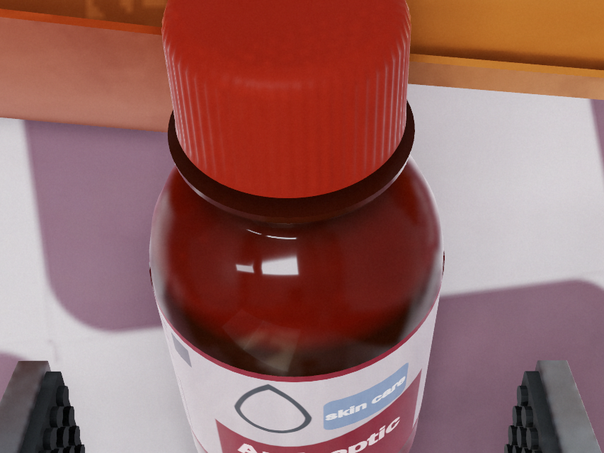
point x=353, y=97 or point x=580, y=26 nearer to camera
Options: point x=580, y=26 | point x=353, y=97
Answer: point x=353, y=97
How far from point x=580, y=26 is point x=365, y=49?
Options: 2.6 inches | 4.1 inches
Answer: 2.6 inches
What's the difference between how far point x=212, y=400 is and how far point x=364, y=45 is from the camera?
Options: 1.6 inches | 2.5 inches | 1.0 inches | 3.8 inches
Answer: 1.6 inches
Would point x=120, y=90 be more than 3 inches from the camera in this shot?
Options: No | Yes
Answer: Yes
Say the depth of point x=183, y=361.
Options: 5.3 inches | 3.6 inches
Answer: 5.3 inches
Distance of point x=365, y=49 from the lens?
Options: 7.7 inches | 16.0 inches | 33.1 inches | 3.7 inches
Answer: 3.7 inches
